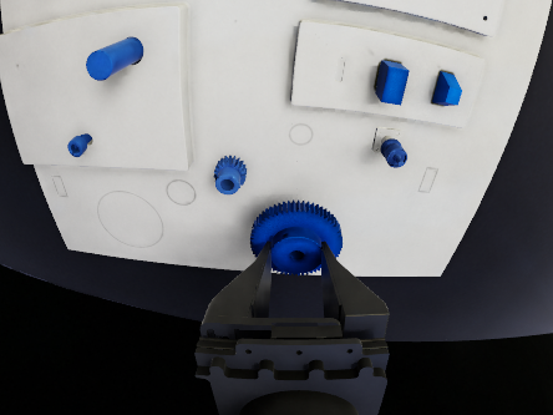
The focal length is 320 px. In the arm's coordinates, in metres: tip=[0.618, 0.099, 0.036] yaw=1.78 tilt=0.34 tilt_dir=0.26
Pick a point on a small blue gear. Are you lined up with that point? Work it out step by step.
Small blue gear: pixel (233, 175)
Going straight down, the gripper lands at: (296, 209)
Offset right in the image ≈ -0.041 m
Offset up in the image ≈ 0.042 m
Image right, in the arm's axes = (cos(yaw), sin(yaw)) = (cos(1.78), sin(1.78)) = (-0.208, 0.978)
Image up, in the arm's axes = (-sin(yaw), cos(yaw)) = (-0.978, -0.208)
Move = offset right * image right + offset up * image up = -0.041 * (-0.208, 0.978) + 0.042 * (-0.978, -0.208) = (-0.033, -0.049) m
Target = tip + move = (0.618, 0.099) + (-0.033, -0.049) = (0.585, 0.050) m
Length of the move = sqrt((-0.033)^2 + (-0.049)^2) = 0.059 m
Lined up (within 0.02 m)? 0.059 >= 0.02, so no
